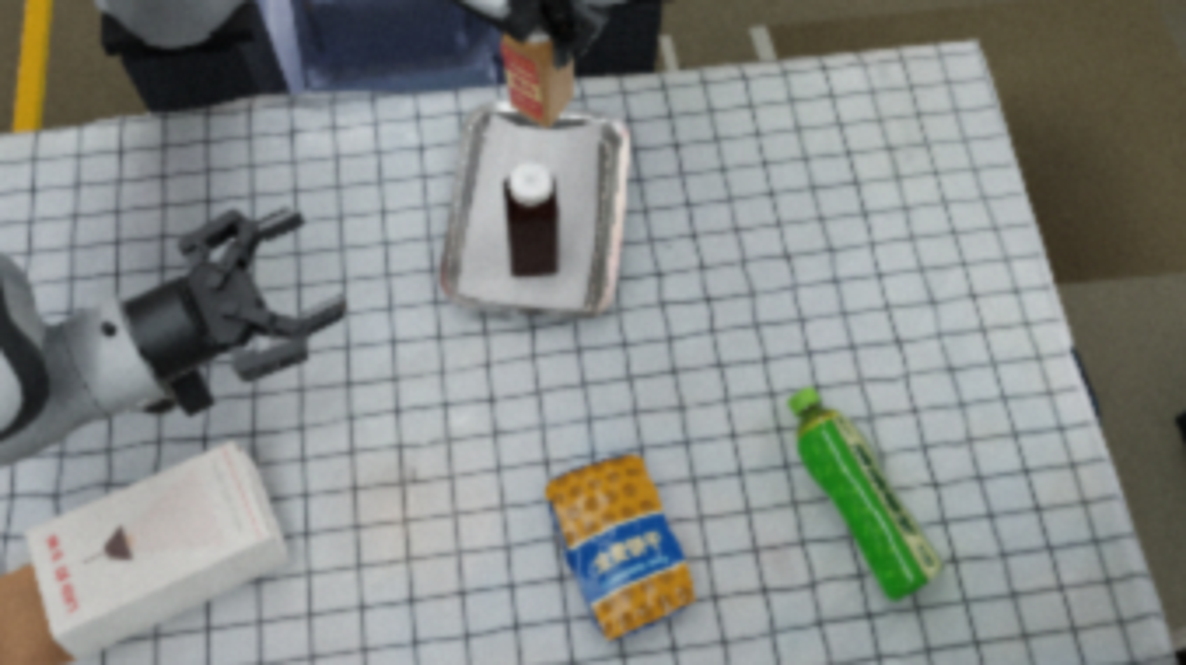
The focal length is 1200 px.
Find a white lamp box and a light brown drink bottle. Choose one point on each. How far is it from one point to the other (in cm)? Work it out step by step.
White lamp box: pixel (197, 547), depth ≈ 107.0 cm
Light brown drink bottle: pixel (547, 96), depth ≈ 112.1 cm
Gap in the image plane ≈ 51.4 cm
Depth gap = 112.1 - 107.0 = 5.1 cm
Distance = √(gap in the image plane² + depth gap²) = √(51.4² + 5.1²) = 51.7 cm
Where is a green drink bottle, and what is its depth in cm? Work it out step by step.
Position in the image: (893, 523)
Edge pixels: (806, 406), (920, 587)
Apparent span = √((920 - 806)² + (587 - 406)²) = 214 px
Physical span ≈ 19.5 cm
Depth = focal length × physical span / apparent span = 1200 × 19.5 / 214 = 109.3 cm
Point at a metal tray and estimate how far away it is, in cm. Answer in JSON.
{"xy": [613, 148], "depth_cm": 134.1}
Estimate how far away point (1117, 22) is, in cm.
234.0
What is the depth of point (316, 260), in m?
1.287
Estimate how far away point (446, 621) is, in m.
1.125
